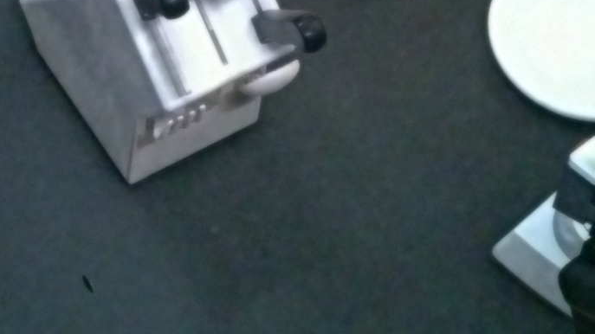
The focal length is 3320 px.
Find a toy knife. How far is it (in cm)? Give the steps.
Position in the image: (289, 23)
Edges: (288, 45), (290, 10)
Span in pixels = √((290 - 288)² + (45 - 10)²) = 35 px
Physical span ≈ 1.6 cm
Depth = focal length × physical span / span in pixels = 3320 × 1.6 / 35 = 151.8 cm
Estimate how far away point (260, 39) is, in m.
1.499
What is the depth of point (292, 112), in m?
1.608
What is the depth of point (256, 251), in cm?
156.5
